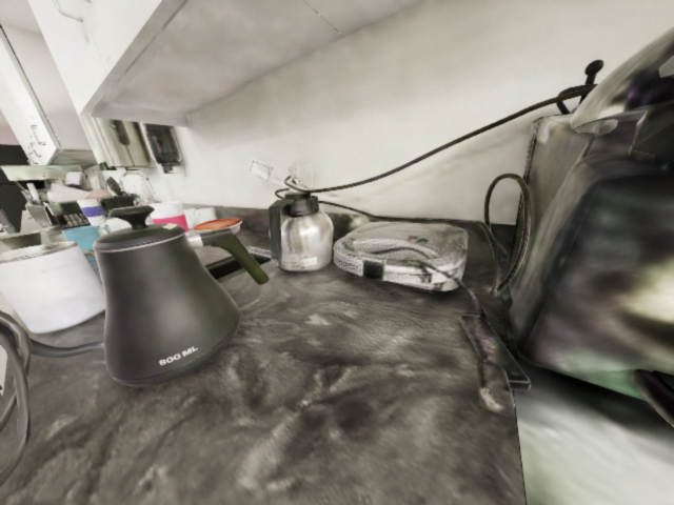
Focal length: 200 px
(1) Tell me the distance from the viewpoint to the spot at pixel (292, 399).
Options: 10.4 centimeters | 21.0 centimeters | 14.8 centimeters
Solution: 21.0 centimeters
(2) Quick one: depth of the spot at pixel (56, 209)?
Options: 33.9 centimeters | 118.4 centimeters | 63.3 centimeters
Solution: 118.4 centimeters
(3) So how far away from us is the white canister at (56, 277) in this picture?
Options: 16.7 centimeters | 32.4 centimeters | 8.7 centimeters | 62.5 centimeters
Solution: 32.4 centimeters
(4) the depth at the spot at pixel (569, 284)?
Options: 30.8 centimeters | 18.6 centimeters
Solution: 18.6 centimeters
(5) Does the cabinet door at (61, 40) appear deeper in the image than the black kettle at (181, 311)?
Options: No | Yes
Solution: Yes
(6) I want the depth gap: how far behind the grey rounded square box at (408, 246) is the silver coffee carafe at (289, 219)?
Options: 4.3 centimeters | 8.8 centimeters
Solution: 8.8 centimeters
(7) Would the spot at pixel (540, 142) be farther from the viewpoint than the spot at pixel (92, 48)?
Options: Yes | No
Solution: No
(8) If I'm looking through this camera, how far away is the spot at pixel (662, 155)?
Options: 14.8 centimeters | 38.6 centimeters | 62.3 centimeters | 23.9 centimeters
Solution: 14.8 centimeters
